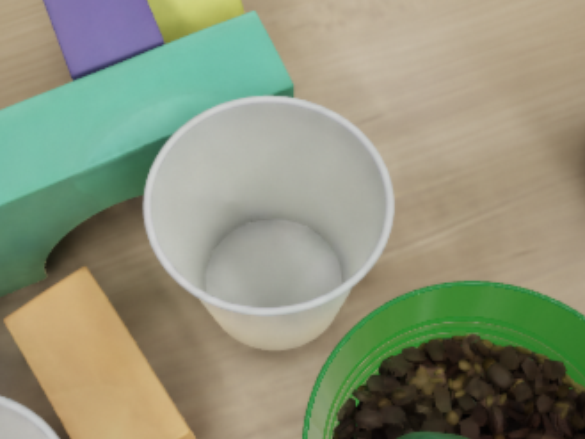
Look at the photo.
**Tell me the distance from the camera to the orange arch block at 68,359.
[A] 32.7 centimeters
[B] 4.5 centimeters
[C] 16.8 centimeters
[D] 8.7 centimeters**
A

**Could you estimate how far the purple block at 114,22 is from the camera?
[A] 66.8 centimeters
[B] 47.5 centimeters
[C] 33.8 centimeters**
C

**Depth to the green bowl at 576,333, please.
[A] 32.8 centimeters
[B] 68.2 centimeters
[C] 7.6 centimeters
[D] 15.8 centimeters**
A

